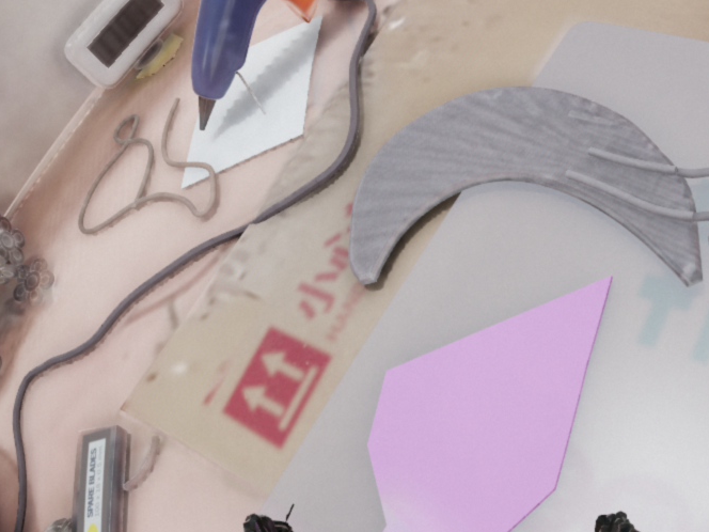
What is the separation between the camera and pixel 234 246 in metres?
0.300

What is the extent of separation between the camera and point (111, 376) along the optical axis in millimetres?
308

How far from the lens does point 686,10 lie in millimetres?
242

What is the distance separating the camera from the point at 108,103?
452 mm

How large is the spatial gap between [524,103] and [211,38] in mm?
160

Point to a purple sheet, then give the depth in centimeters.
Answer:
(435, 468), 20.0 centimeters

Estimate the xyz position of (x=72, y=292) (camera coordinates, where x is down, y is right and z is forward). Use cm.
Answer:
(1.4, -15.9, 36.0)

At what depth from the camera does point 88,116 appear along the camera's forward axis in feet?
1.506

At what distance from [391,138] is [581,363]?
127 millimetres

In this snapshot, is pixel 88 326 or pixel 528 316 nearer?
pixel 528 316

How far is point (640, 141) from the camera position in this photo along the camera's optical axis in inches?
8.44

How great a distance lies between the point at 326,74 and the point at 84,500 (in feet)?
0.763

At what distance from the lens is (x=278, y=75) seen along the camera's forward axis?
356mm

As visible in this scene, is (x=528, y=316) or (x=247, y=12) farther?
(x=247, y=12)

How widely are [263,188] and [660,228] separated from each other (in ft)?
0.608

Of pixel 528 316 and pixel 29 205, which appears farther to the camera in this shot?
pixel 29 205

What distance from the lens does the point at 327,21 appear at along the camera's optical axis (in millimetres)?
364

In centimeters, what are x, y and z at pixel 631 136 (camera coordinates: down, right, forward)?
(-4.6, 9.5, 21.7)
